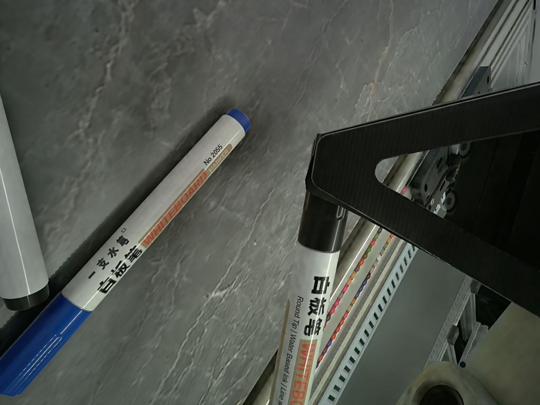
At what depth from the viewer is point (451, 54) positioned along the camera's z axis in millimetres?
328

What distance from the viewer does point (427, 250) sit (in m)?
0.087

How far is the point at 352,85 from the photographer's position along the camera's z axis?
0.223 meters

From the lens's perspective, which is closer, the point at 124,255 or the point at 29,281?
the point at 29,281

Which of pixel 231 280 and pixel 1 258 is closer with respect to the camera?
pixel 1 258

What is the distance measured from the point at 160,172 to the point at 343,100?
0.455 ft

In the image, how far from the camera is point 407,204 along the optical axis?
0.085 metres

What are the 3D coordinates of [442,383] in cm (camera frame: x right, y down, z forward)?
(6.6, 6.9, 12.4)

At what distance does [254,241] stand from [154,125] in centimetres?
9.1

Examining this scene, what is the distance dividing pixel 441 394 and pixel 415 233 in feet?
0.254

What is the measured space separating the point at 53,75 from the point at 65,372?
0.117 metres

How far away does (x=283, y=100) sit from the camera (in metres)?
0.182

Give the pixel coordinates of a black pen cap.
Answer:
(319, 230)

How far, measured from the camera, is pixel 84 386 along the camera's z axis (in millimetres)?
142

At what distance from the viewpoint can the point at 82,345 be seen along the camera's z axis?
13.7 centimetres

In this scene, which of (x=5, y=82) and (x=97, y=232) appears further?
(x=97, y=232)

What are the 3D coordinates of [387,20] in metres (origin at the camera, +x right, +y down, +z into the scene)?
(0.085, -0.132, 0.234)

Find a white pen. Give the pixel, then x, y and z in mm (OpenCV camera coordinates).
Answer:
(298, 358), at (9, 51, 105)

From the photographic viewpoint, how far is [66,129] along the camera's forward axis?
0.371 ft

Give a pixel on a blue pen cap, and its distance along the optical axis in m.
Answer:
(36,346), 0.112 m
